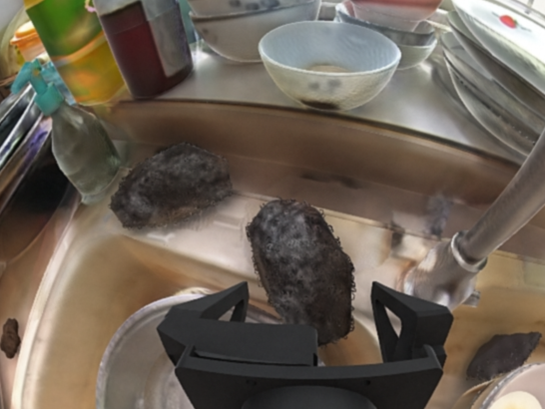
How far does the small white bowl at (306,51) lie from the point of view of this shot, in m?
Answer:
0.223 m.
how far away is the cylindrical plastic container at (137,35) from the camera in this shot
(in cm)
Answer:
19.5 cm.
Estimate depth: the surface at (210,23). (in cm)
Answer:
20.7 cm.
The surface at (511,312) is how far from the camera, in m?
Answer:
0.201 m.
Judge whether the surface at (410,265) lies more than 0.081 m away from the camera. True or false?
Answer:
True.
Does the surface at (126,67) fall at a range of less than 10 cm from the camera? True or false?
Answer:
False.
